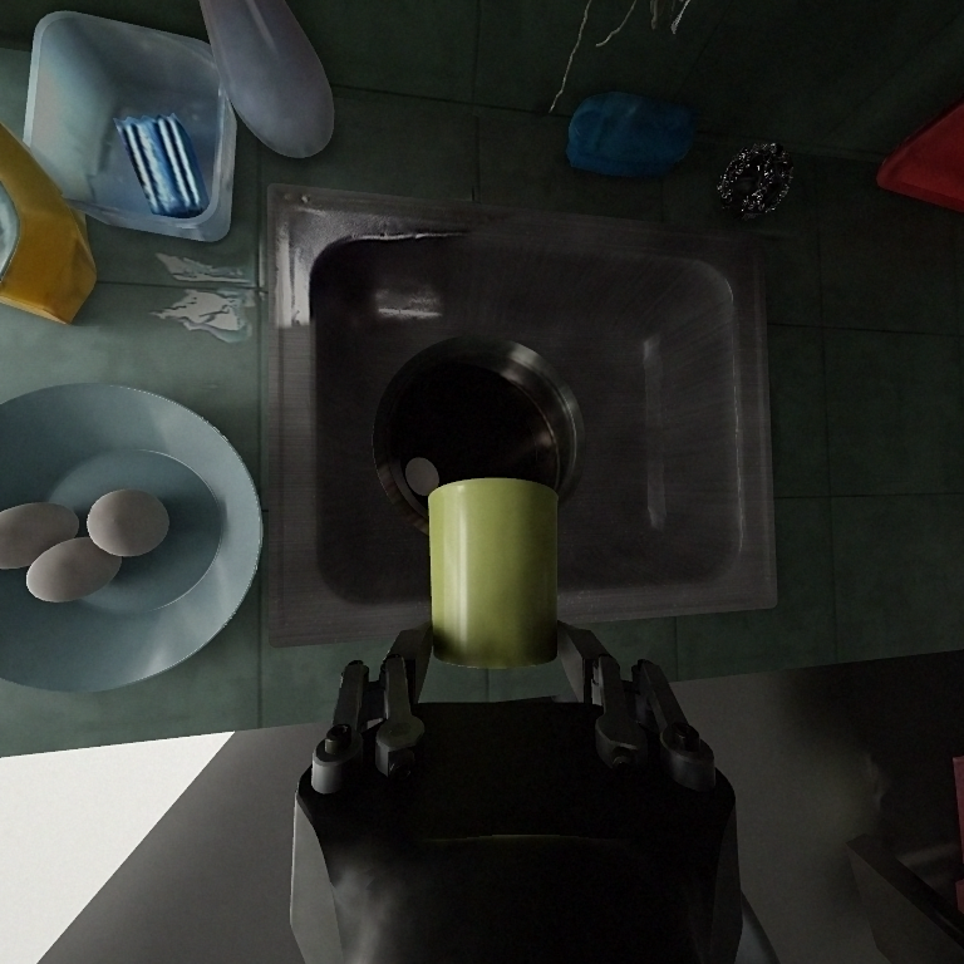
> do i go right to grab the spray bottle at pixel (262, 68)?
nope
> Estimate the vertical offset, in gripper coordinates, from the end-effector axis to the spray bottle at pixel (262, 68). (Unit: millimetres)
398 millimeters up
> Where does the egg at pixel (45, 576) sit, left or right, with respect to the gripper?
left
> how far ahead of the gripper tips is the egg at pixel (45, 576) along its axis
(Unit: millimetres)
32 millimeters
